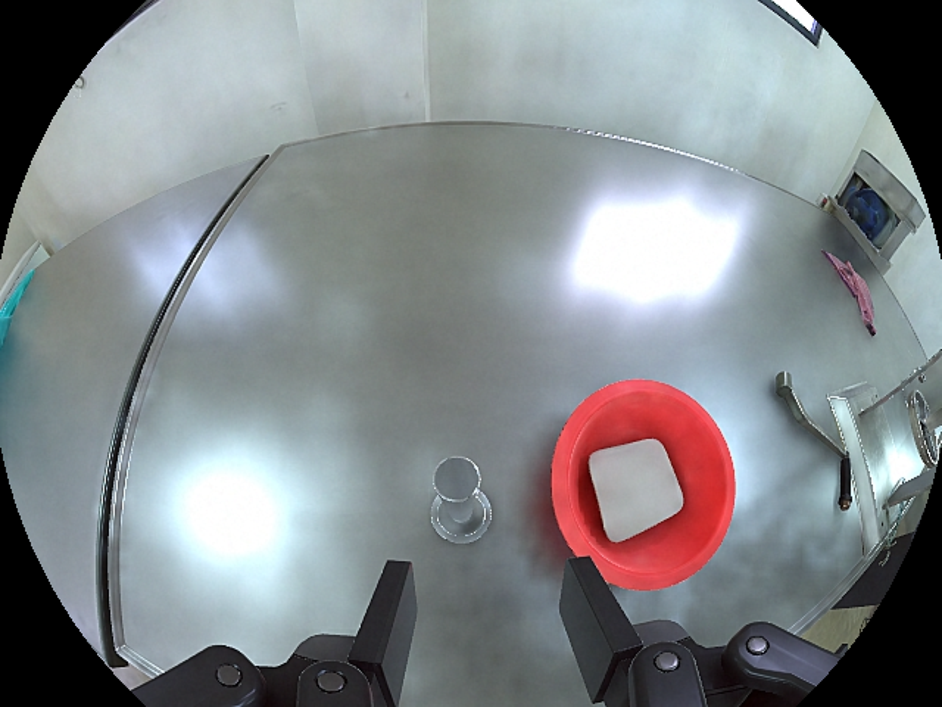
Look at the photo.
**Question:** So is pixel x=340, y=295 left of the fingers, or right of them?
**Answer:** Left

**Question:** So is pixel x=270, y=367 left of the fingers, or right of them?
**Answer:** Left

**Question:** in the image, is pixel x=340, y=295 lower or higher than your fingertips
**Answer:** Higher

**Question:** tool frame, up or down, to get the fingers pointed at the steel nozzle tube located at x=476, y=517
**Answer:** Down

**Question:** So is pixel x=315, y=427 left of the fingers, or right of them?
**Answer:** Left

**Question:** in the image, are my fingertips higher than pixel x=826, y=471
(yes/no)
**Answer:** No

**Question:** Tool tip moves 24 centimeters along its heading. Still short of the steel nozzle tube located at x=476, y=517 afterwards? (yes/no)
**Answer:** No

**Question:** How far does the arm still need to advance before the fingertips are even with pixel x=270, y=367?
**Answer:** 24.8 centimeters

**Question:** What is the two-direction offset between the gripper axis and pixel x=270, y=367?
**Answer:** Left 23.2 centimeters, then up 4.7 centimeters

